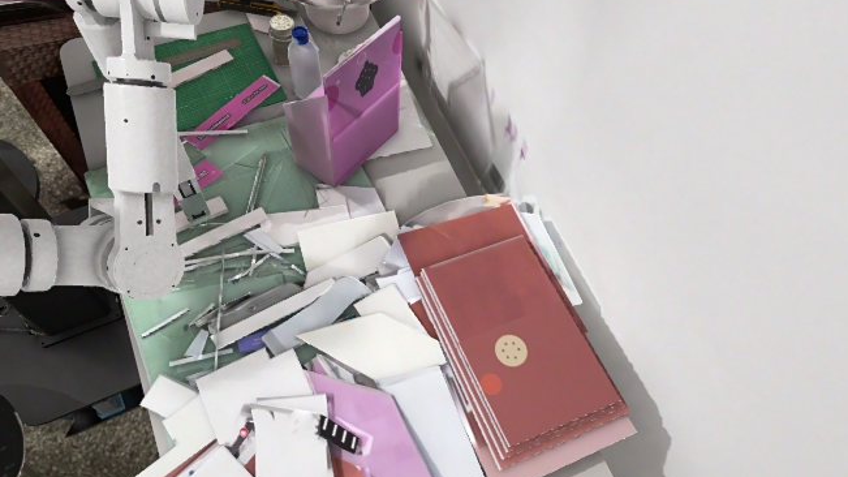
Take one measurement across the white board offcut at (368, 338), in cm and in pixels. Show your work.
Actual size ≈ 10.7 cm
Opposite edges: (363, 315), (377, 379)
Apparent size = √((377 − 363)² + (379 − 315)²) = 66 px
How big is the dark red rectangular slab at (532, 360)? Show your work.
Actual size ≈ 32.0 cm
Opposite edges: (479, 249), (564, 424)
Apparent size = √((564 − 479)² + (424 − 249)²) = 195 px
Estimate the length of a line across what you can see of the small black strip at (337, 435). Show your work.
Actual size ≈ 6.4 cm
Opposite edges: (319, 424), (356, 447)
Apparent size = √((356 − 319)² + (447 − 424)²) = 44 px
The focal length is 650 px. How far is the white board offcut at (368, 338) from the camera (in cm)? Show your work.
Distance from the camera = focal length × actual size / apparent size = 650 × 10.7 / 66 = 105.4 cm
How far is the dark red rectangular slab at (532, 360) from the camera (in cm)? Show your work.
Distance from the camera = focal length × actual size / apparent size = 650 × 32.0 / 195 = 106.7 cm
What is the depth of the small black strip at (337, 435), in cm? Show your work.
Distance from the camera = focal length × actual size / apparent size = 650 × 6.4 / 44 = 94.5 cm
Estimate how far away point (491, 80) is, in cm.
122.4
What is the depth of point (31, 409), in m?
1.428
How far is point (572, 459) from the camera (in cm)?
99.0
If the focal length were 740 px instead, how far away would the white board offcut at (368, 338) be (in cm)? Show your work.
Distance from the camera = focal length × actual size / apparent size = 740 × 10.7 / 66 = 120.0 cm
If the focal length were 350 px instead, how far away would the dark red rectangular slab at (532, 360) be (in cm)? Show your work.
Distance from the camera = focal length × actual size / apparent size = 350 × 32.0 / 195 = 57.4 cm
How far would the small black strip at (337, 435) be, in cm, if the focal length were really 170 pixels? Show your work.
Distance from the camera = focal length × actual size / apparent size = 170 × 6.4 / 44 = 24.7 cm
